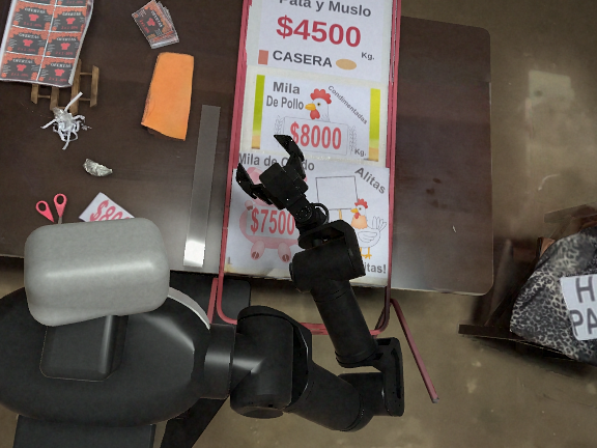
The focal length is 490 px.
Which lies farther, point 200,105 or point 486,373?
point 486,373

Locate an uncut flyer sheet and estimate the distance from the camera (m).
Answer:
[22, 42], 1.226 m

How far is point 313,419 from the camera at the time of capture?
2.551 ft

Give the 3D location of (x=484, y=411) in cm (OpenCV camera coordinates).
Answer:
(77.6, 78.4, 210.0)

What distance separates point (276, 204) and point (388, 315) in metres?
0.480

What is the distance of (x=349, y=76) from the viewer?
4.490 ft

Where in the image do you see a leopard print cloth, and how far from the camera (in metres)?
(539, 301), 1.704 metres

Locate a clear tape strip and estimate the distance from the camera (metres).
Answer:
(190,260), 1.221 metres

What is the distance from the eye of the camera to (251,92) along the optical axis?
4.302ft

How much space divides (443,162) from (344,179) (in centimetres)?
30.1

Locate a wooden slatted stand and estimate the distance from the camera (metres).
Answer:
(75, 104), 1.217 metres

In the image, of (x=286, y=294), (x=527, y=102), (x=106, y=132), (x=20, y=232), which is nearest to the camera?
(x=20, y=232)

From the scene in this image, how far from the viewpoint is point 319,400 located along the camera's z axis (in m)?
0.749

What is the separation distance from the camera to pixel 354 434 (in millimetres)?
1984

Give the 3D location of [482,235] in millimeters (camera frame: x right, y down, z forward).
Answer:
(506, 33, 1385)

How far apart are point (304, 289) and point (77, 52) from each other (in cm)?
85.2

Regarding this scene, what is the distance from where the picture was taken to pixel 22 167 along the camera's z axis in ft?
3.876

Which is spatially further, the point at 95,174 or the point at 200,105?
the point at 200,105

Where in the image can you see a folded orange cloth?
[167,120]

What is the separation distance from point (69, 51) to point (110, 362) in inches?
39.00

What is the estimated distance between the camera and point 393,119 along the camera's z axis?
1.373 meters

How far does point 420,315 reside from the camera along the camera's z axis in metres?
2.115
